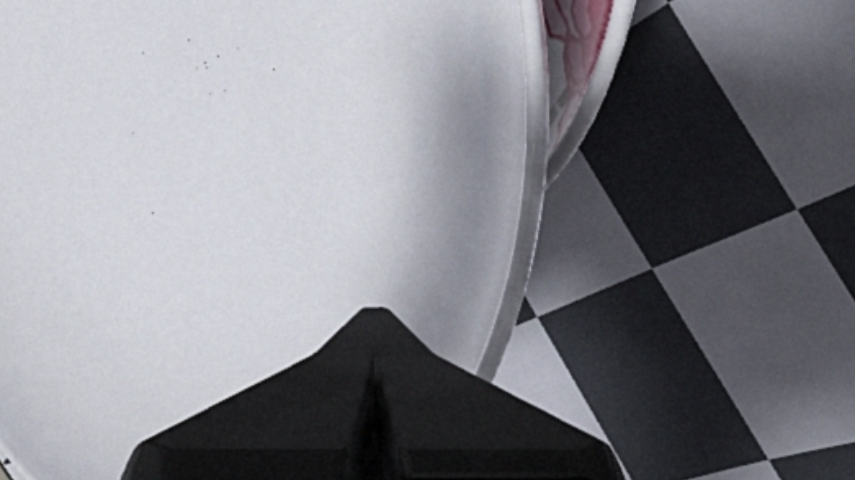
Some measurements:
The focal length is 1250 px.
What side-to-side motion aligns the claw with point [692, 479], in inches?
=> 2.7 inches right
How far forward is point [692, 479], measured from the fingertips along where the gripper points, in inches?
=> approx. 2.5 inches
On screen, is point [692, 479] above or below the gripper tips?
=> below
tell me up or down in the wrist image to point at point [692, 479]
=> down
